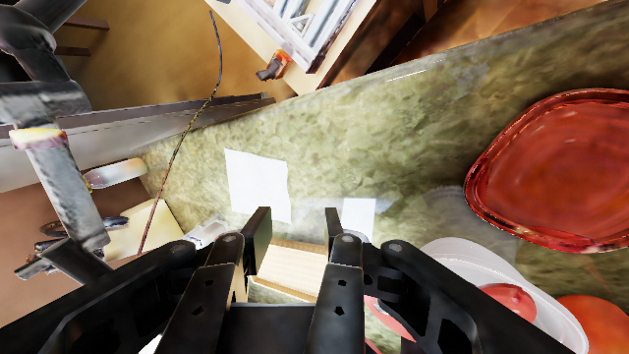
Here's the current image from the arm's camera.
To line the gripper up with pixel (49,145) in its own frame, it must move 4 centimeters up.
Laterally, the paper at (266,179) lies away from the gripper tips by 9 centimeters to the left.
The gap from the gripper tips to the wooden tray wall at (319,252) is around 31 centimeters.
In the pointing direction, the distance still to close between the jaws and the paper at (266,179) is 29 centimeters.
From the wrist cam's viewpoint, getting the tool on pixel (234,148) means going up.
Right now, pixel (476,189) is 24 centimeters from the gripper tips.
To bring the tool in line with pixel (234,148), nudge it left.
